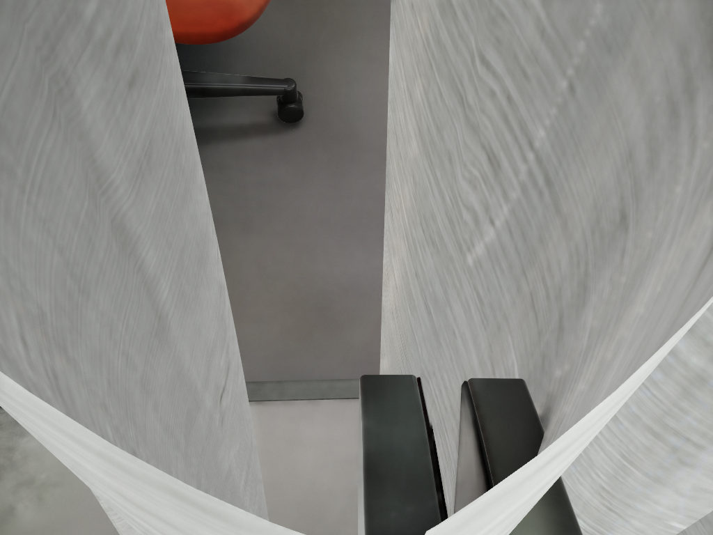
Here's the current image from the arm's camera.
- distance from pixel (x=280, y=218) to pixel (x=10, y=128), in centimetres? Digits only.
= 159.6
- From the camera's point of view, is pixel (x=27, y=436) or pixel (x=574, y=113) farther away?
= pixel (x=27, y=436)
- farther from camera: pixel (x=10, y=128) or pixel (x=280, y=218)?
= pixel (x=280, y=218)
- Tell me the distance from the viewpoint to pixel (x=123, y=292). Answer in centimetres. Digits only.
= 9.8
- Could you estimate how far pixel (x=530, y=147) is from the camera, in centimetres? Digits only.
= 9.7
- What's the z-distance of pixel (x=209, y=425) from the camera, in centimetres? Digits only.
= 16.0
